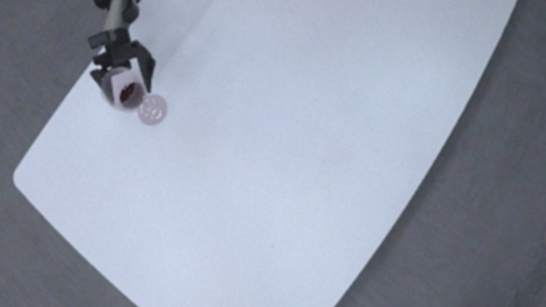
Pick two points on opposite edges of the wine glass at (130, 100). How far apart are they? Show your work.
Actual size ≈ 6.6 cm
Edges: (121, 111), (144, 85)
Size in pixels = √((144 − 121)² + (111 − 85)²) = 35 px
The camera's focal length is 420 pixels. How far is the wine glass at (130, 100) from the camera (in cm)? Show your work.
Depth = focal length × actual size / size in pixels = 420 × 6.6 / 35 = 79.2 cm
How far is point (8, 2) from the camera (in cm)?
212.4
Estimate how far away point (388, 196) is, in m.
0.861
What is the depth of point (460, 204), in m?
1.531
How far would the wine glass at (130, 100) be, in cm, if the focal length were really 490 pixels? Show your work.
Depth = focal length × actual size / size in pixels = 490 × 6.6 / 35 = 92.4 cm
